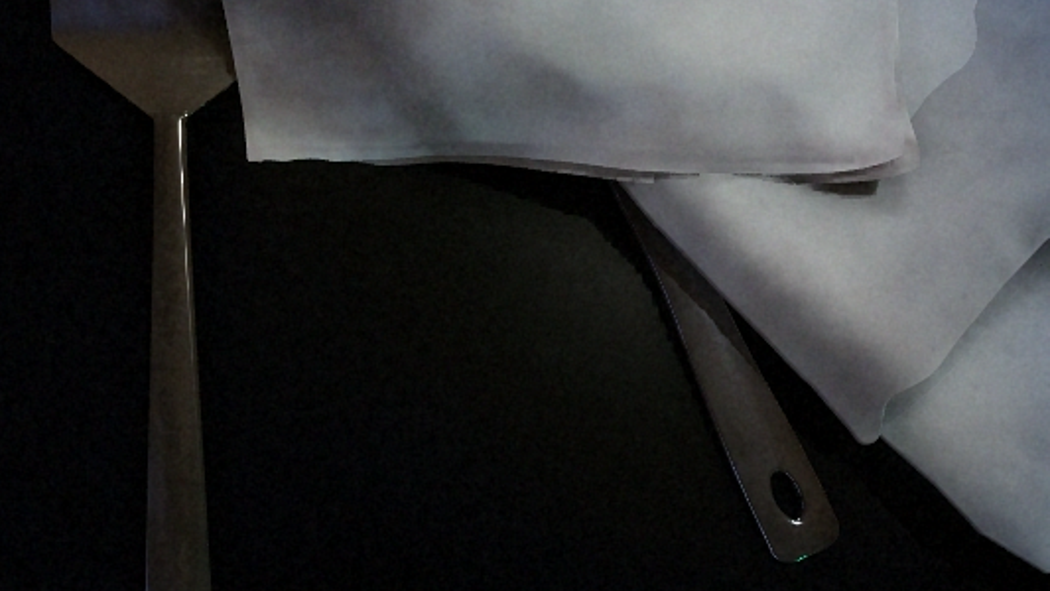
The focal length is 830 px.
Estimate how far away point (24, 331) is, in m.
0.22
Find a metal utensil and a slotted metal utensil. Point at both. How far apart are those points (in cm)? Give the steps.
Metal utensil: at (747, 436), depth ≈ 21.4 cm
Slotted metal utensil: at (142, 26), depth ≈ 22.0 cm
Offset across the image ≈ 19.1 cm
Depth offset = 22.0 - 21.4 = 0.6 cm
Total distance = √(offset across the image² + depth offset²) = √(19.1² + 0.6²) = 19.1 cm
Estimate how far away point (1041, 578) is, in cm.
21.7
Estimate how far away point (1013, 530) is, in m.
0.20
